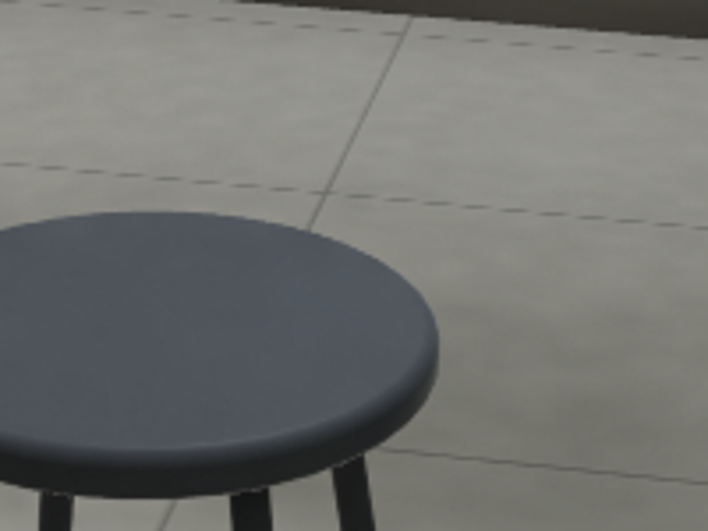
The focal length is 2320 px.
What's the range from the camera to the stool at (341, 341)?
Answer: About 1.26 meters
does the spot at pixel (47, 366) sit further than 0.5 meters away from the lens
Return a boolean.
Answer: True
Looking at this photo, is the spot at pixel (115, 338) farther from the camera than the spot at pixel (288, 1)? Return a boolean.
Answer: False
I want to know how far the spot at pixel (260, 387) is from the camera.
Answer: About 1.20 meters
